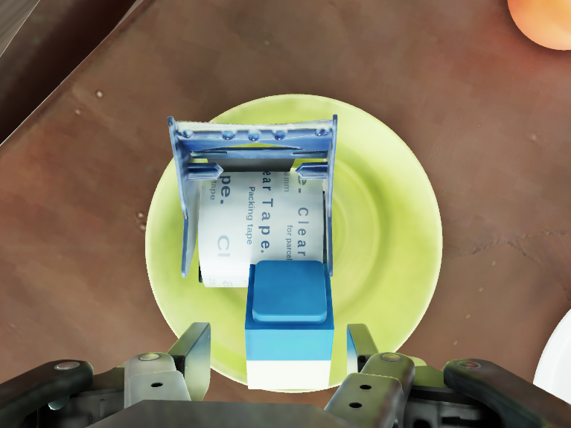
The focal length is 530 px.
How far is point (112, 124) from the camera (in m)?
0.264
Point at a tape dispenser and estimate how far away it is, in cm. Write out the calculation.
Location: (263, 207)
Edges: (181, 202), (331, 200)
Apparent size = √((331 - 181)² + (202 - 200)²) = 150 px
Actual size ≈ 5.5 cm
Distance = focal length · actual size / apparent size = 530 · 5.5 / 150 = 19.4 cm
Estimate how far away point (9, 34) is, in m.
1.018
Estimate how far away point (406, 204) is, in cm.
24.1
